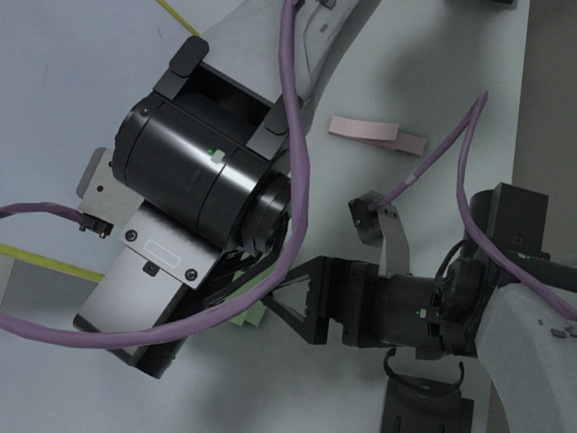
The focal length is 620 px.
How far into the scene is the pink sticky note at (409, 140), counting from the camera? Answer in a sentence.
The camera is separated from the pink sticky note at (409, 140) by 0.672 m.

Find the depth of the point at (454, 368). Answer in a sentence.
In camera coordinates, the point at (454, 368) has a depth of 0.622 m.

Which is nearer to us in this shot, the point at (514, 124) or the point at (119, 141)? Answer in a sentence.
The point at (514, 124) and the point at (119, 141) differ in depth, and the closer of them is the point at (119, 141).

distance camera the point at (167, 176)
Answer in a sentence.
The image puts the point at (167, 176) at a depth of 0.275 m.

